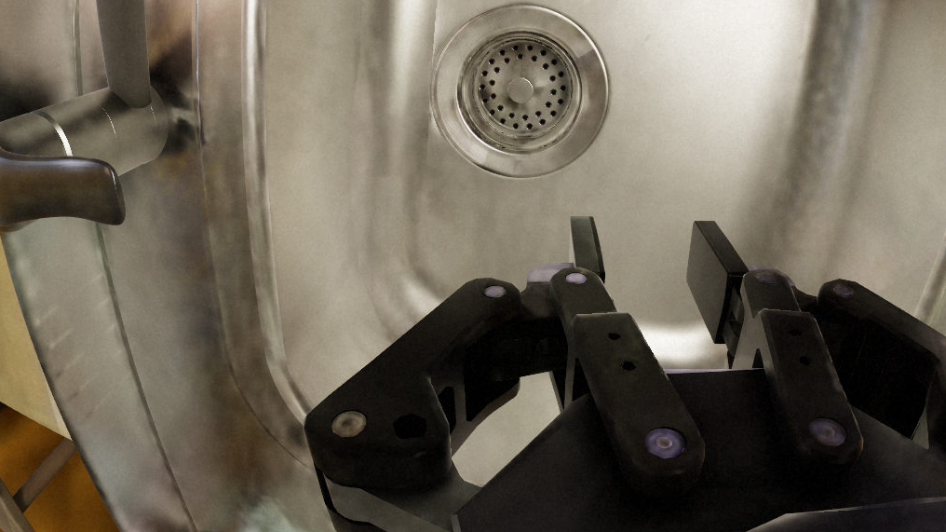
Operator: Along the direction of approach, how far does point (170, 65) lie ahead of the tips?
1. 1.5 inches
2. 4.8 inches
3. 2.7 inches
4. 8.4 inches
Robot: 3
Operator: Check which is nearer my gripper tips — point (26, 228) or the sink strainer at pixel (519, 110).
1. point (26, 228)
2. the sink strainer at pixel (519, 110)
Robot: 2
Operator: Report point (170, 65)'s offset above or below the gripper's aim line in the gripper's own frame.
1. 2.2 inches up
2. 2.2 inches down
Robot: 1
Operator: From the jaws, how far left or right is point (170, 65)?
1. 8.1 inches right
2. 8.1 inches left
Robot: 2
